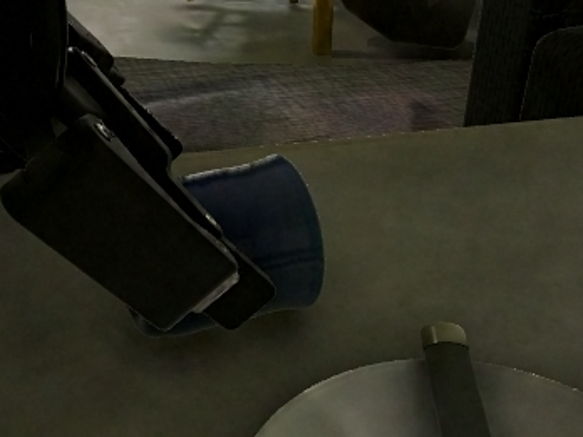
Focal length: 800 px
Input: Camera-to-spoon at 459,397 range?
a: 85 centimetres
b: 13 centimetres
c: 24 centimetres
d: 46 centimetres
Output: c
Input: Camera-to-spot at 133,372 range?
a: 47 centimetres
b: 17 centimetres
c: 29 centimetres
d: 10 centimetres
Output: c
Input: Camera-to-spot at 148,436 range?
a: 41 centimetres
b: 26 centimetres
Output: b
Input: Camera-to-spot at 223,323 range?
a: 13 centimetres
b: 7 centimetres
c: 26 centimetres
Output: c
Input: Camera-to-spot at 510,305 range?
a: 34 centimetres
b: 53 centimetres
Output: a
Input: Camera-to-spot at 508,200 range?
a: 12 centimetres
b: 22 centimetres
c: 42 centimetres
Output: c
